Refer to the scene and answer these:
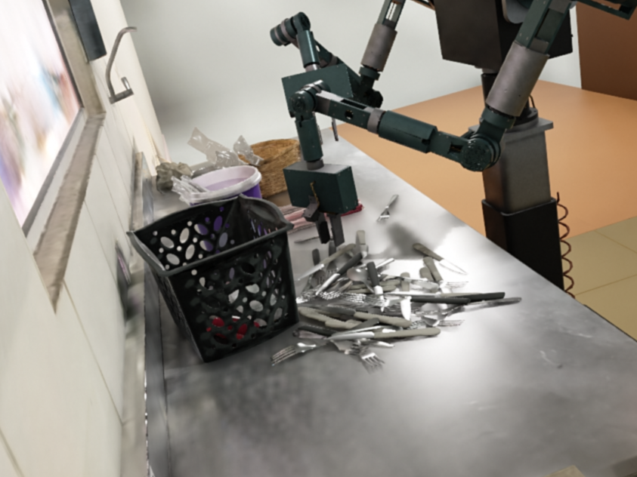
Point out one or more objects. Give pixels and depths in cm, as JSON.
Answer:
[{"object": "black perforated basket", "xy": [190, 300], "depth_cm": 108.4}, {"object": "beige handled knife", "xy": [359, 315], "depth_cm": 114.6}, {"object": "crumpled clear bags", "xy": [222, 156], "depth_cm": 182.2}]

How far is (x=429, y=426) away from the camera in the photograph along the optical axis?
2.876ft

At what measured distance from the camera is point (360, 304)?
1.198 m

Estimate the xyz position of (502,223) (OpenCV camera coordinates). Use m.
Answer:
(0.443, -0.037, 1.621)

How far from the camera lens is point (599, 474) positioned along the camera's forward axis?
743 millimetres

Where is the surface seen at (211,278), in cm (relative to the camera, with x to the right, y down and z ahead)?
(-17.0, 6.5, 108.0)

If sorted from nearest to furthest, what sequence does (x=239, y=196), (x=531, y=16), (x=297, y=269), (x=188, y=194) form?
(x=531, y=16)
(x=239, y=196)
(x=297, y=269)
(x=188, y=194)

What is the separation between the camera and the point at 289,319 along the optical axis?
3.891 ft

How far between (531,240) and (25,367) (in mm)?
1320

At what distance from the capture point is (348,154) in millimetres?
2125

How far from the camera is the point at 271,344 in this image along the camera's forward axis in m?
1.154

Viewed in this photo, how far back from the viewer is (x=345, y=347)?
1.084 m

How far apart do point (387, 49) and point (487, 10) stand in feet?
1.574

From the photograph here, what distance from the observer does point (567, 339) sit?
0.984m

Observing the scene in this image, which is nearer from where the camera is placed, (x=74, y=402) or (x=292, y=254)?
(x=74, y=402)

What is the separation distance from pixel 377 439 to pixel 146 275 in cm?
64.0

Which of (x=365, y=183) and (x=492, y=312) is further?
(x=365, y=183)

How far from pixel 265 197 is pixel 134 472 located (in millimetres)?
1198
